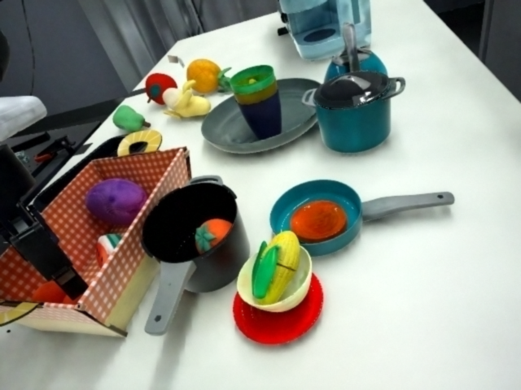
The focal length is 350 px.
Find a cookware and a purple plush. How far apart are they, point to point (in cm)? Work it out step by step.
Cookware: at (338, 88), depth ~ 52.1 cm
Purple plush: at (107, 205), depth ~ 50.4 cm
Offset in the image plane ~ 37.8 cm
Depth offset = 52.1 - 50.4 = 1.7 cm
Total distance = sqrt(offset in the image plane**2 + depth offset**2) = sqrt(37.8**2 + 1.7**2) = 37.8 cm
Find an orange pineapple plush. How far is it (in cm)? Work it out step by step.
Pixel: (203, 74)
Edge pixels: (186, 75), (224, 75)
Span in pixels = 224 - 186 = 38 px
Physical span ~ 9.9 cm
Distance = focal length * physical span / span in pixels = 350 * 9.9 / 38 = 91.2 cm
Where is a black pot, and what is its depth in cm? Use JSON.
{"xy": [217, 264], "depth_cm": 38.0}
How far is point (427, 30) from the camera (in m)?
0.825
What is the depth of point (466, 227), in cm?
38.4
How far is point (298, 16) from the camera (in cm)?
91.6
